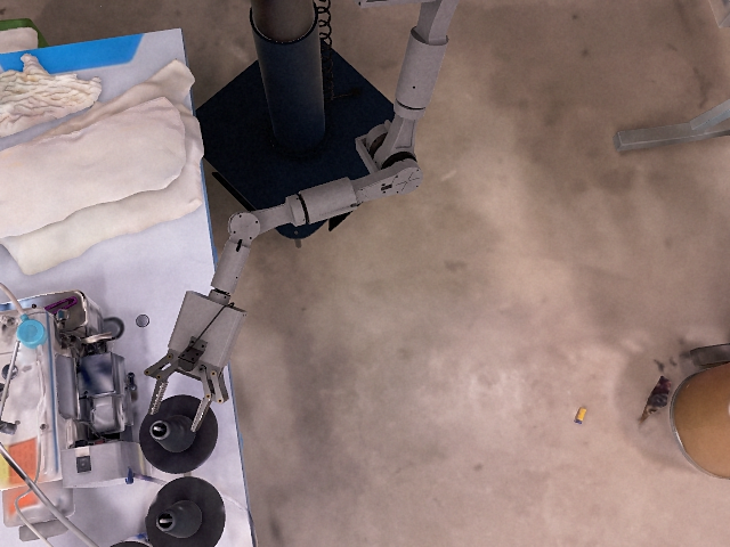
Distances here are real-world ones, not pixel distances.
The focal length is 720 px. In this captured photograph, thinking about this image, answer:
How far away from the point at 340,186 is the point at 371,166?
0.268 ft

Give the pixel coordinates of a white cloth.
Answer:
(148, 144)

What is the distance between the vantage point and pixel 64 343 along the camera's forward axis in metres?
1.248

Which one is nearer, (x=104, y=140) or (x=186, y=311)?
(x=186, y=311)

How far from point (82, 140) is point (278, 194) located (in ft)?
2.360

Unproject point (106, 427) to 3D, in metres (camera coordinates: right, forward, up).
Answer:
(-0.449, 1.255, -0.269)

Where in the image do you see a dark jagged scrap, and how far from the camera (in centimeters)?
(659, 394), 220.8 centimeters

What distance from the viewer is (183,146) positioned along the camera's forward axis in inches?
58.08

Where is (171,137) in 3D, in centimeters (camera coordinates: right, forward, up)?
(-39.5, 147.5, 27.9)

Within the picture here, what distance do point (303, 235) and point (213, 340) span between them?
97.2cm

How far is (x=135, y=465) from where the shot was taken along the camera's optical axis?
1253mm

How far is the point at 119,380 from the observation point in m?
1.283

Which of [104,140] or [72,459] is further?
[104,140]

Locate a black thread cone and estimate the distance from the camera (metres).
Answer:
[171,440], 1.131 metres

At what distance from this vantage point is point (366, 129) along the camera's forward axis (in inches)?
85.31

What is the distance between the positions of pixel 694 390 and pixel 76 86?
182.7cm

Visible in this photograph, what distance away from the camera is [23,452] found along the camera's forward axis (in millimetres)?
1132

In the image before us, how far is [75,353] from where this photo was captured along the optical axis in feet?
4.217

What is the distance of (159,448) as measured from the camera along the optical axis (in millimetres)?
1205

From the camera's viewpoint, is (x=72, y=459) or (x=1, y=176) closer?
(x=72, y=459)
